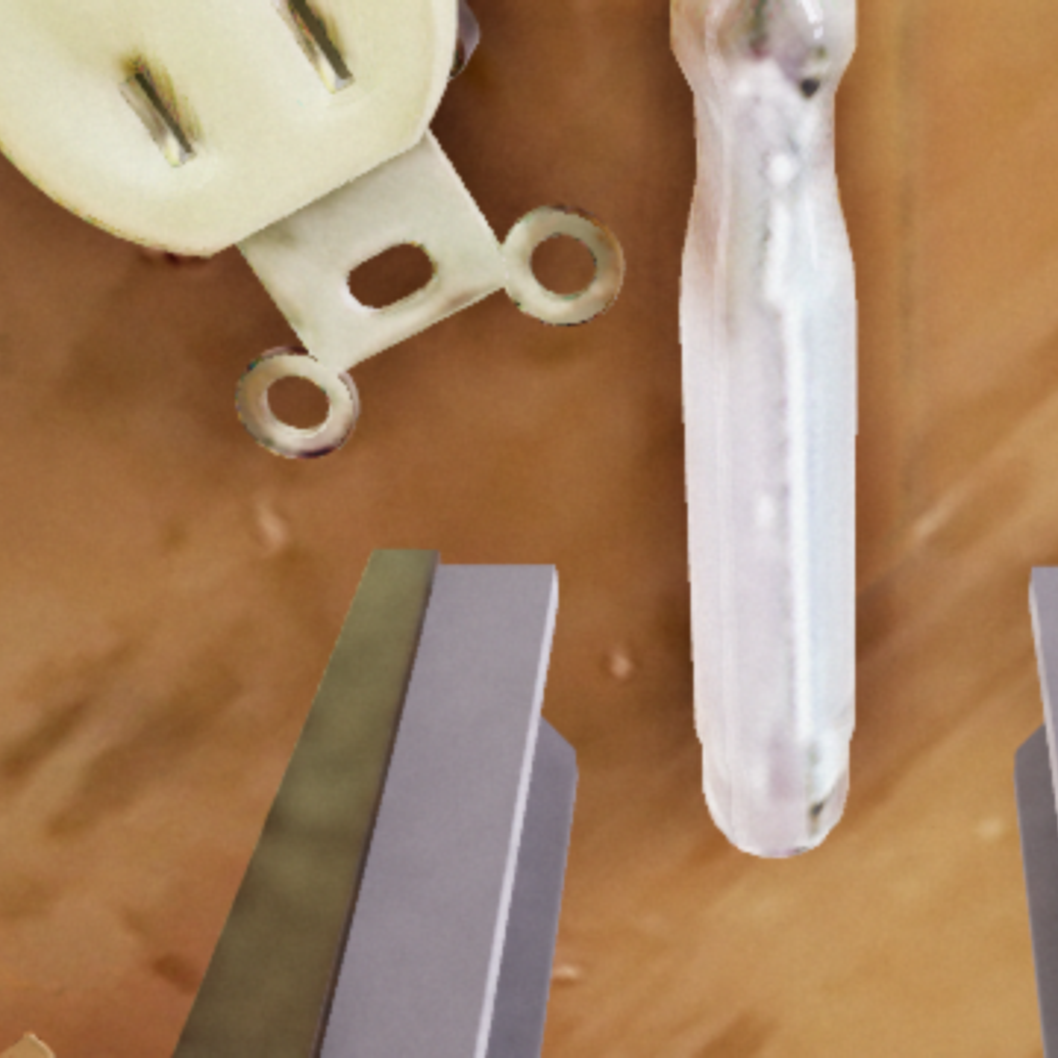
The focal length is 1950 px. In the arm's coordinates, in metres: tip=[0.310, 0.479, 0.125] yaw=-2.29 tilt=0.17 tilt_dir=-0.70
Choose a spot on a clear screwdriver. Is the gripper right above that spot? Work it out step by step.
Clear screwdriver: pixel (792, 360)
Going straight down, the gripper lands at: (798, 497)
Offset right in the image ≈ 0.000 m
Offset up in the image ≈ 0.012 m
Image right, in the arm's axes = (cos(yaw), sin(yaw)) = (cos(-2.29), sin(-2.29)) = (-0.659, -0.752)
Image up, in the arm's axes = (-sin(yaw), cos(yaw)) = (0.752, -0.659)
Move = offset right × image right + offset up × image up = 0.000 × (-0.659, -0.752) + 0.012 × (0.752, -0.659) = (0.009, -0.008) m
Target = tip + move = (0.310, 0.479) + (0.009, -0.008) = (0.319, 0.471) m
Distance to move = √(0.009² + (-0.008)²) = 0.012 m
Lined up (within 0.02 m)? 0.012 < 0.02, so yes
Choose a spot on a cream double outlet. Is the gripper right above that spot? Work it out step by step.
Cream double outlet: pixel (148, 148)
Going straight down, the gripper lands at: (798, 497)
Offset right in the image ≈ -0.044 m
Offset up in the image ≈ 0.029 m
Image right, in the arm's axes = (cos(yaw), sin(yaw)) = (cos(-2.29), sin(-2.29)) = (-0.659, -0.752)
Image up, in the arm's axes = (-sin(yaw), cos(yaw)) = (0.752, -0.659)
Move = offset right × image right + offset up × image up = -0.044 × (-0.659, -0.752) + 0.029 × (0.752, -0.659) = (0.051, 0.014) m
Target = tip + move = (0.310, 0.479) + (0.051, 0.014) = (0.361, 0.493) m
Distance to move = √(0.051² + 0.014²) = 0.053 m
Lined up (within 0.02 m)? 0.053 ≥ 0.02, so no
